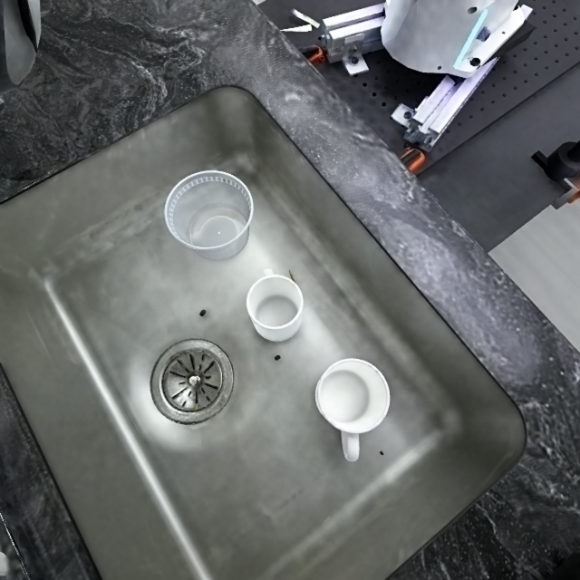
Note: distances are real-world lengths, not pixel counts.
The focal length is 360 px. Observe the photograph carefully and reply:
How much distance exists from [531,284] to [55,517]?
1.45 meters

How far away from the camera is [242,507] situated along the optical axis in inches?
17.48

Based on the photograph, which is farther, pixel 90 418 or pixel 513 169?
pixel 513 169

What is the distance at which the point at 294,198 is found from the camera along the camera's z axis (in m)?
0.53

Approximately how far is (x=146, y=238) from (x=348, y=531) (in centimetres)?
47.5

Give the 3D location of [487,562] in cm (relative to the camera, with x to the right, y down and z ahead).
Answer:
(16.7, 23.0, 30.6)

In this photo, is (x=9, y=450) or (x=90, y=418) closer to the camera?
(x=9, y=450)

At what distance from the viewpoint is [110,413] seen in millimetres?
467

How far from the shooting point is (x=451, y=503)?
340 mm

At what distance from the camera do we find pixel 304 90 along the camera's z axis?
0.45 m

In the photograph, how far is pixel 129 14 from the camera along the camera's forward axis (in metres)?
0.49

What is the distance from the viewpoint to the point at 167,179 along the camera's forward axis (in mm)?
531

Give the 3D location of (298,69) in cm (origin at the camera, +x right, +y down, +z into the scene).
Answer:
(1.1, -28.2, 46.2)

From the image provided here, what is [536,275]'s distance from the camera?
4.229 ft

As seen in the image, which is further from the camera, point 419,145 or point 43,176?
point 419,145

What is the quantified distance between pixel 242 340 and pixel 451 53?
1.619 ft

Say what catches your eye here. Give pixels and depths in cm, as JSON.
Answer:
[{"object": "clear container", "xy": [197, 193], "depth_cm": 52.1}, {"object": "sink drain strainer", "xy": [186, 386], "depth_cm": 51.2}, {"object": "white mug", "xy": [340, 387], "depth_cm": 47.9}]

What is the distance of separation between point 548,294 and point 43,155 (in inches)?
58.05
